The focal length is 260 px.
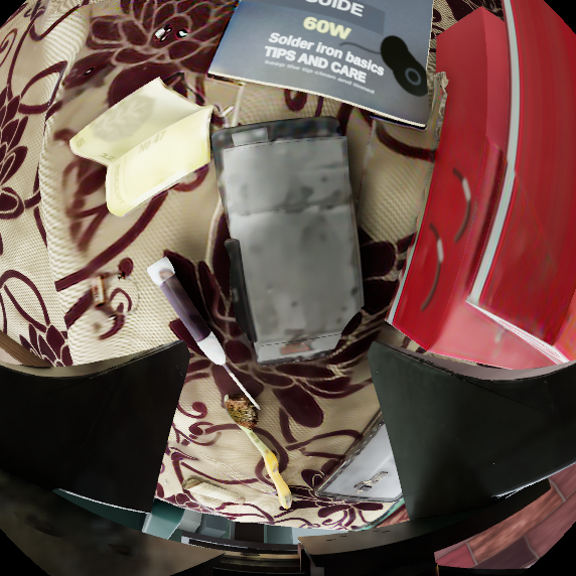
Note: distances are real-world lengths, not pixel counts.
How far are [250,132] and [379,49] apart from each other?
0.103 meters

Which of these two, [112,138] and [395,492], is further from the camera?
[395,492]

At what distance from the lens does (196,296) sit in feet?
0.511

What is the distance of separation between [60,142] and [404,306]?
235mm

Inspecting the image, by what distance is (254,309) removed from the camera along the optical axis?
151 mm

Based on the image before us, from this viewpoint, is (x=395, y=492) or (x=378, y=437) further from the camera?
(x=395, y=492)

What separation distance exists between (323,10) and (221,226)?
15.8cm

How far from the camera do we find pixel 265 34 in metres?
0.102

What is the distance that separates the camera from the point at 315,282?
14.8cm

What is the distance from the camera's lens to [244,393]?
179mm

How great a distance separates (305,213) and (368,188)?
0.136 ft

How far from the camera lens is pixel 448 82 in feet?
0.331

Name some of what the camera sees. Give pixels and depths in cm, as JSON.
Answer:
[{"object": "grey user guide", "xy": [292, 29], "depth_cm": 10.1}, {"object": "red box", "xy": [430, 320], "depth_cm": 11.8}, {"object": "yellow folded paper", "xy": [148, 154], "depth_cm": 11.7}, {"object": "beige paper roll", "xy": [195, 485], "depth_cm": 20.8}]

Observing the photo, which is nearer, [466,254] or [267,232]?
[466,254]

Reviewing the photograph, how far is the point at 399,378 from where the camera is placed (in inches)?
3.35

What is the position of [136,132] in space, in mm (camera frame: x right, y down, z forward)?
(-86, -87, 112)

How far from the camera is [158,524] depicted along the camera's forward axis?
0.325 meters

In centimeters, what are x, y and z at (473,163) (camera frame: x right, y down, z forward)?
(9.0, -5.9, 9.3)
